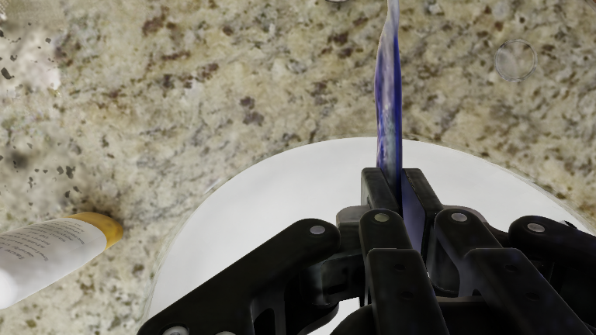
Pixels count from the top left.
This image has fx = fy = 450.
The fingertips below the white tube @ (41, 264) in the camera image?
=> No.
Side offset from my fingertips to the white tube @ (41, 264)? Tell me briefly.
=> It comes to 15.0 cm to the left.
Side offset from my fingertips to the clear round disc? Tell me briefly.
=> It comes to 9.7 cm to the right.
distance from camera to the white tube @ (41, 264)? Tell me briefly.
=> 20.0 cm.
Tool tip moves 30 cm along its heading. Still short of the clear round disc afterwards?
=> No.
